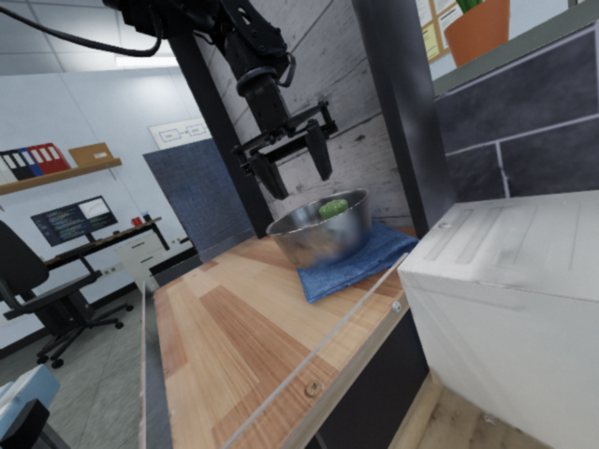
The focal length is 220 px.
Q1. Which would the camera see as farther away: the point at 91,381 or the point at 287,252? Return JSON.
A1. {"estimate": "point at 91,381"}

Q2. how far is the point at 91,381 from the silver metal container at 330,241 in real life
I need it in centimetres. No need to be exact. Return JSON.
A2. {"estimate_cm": 175}

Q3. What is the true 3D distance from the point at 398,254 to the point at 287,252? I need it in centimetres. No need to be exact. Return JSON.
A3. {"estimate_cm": 10}

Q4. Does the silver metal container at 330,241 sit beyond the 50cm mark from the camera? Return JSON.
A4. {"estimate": false}

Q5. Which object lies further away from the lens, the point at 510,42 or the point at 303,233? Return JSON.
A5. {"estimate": "point at 510,42"}

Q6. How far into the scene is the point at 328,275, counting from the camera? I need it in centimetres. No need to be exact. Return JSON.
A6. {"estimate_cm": 19}

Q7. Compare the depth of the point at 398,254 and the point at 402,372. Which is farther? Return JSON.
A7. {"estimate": "point at 398,254"}

